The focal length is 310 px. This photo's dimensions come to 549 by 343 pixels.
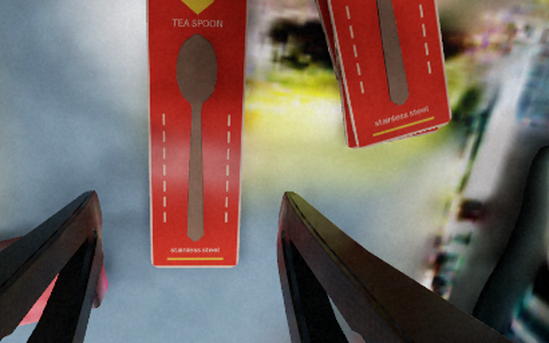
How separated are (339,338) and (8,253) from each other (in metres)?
0.08

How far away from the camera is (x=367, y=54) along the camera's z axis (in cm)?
13.8

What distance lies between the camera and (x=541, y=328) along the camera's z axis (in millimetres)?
140

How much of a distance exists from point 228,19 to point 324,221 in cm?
9.2

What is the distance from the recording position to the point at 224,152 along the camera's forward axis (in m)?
0.14

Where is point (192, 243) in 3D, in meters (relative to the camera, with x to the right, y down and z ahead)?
(-0.044, 0.034, 0.151)

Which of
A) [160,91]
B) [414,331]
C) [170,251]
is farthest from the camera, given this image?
[170,251]

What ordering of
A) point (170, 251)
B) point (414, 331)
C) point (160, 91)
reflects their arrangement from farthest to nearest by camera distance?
point (170, 251)
point (160, 91)
point (414, 331)

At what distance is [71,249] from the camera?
0.226 feet

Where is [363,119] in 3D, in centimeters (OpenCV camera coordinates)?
(3.5, -2.5, 14.7)

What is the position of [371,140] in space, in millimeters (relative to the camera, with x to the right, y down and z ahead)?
(39, -16, 151)

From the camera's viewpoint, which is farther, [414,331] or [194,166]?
[194,166]

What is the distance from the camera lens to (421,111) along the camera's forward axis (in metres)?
0.15

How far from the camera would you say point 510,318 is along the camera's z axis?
0.503ft

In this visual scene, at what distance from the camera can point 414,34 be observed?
141 mm

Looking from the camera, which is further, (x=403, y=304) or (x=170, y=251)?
(x=170, y=251)

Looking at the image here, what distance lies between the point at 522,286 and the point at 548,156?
57 mm

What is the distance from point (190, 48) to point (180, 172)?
0.06 meters

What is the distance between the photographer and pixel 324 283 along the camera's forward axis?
7.4cm

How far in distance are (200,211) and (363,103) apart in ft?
0.29

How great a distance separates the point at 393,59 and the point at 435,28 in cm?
2.2

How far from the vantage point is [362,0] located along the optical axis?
0.429 ft

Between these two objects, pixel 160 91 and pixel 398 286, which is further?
pixel 160 91
